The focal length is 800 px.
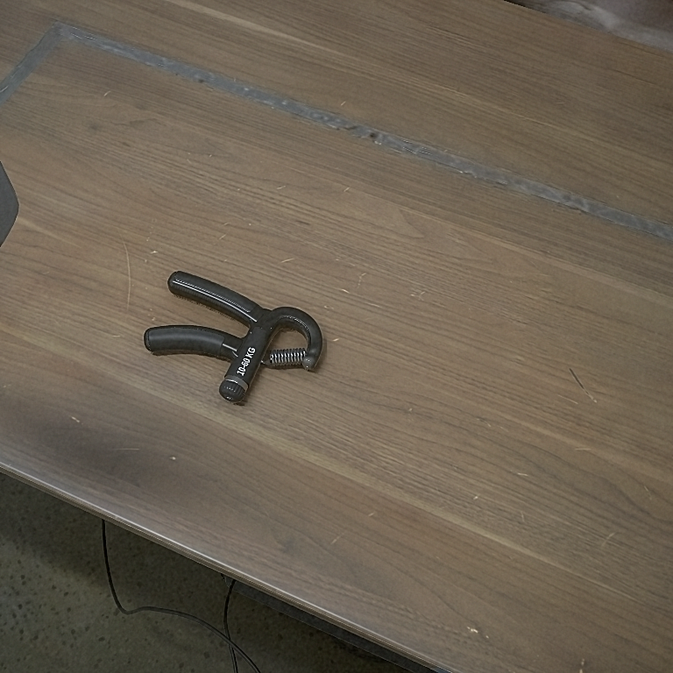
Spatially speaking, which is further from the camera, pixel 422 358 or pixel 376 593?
pixel 422 358

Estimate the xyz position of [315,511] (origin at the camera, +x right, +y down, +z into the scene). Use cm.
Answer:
(-1.8, 14.3, 65.1)

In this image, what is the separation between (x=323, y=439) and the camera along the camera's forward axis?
26.83 inches

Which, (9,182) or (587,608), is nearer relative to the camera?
(9,182)

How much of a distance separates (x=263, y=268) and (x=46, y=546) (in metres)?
0.969

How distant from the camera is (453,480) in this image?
67.0cm

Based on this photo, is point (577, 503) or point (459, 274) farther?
point (459, 274)

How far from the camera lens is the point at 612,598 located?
2.067 feet

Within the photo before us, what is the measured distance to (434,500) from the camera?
0.660 m

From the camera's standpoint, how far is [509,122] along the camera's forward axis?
34.11 inches

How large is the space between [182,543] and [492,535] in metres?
0.249

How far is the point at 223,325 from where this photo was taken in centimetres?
72.9

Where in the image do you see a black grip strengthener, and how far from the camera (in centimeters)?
[217,340], 69.7 centimeters

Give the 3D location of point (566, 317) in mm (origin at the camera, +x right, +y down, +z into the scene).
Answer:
(217, -18, 751)

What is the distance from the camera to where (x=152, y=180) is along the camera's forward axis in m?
0.804

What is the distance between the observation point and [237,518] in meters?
0.645

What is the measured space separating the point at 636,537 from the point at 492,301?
24.4cm

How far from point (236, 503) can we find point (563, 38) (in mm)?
659
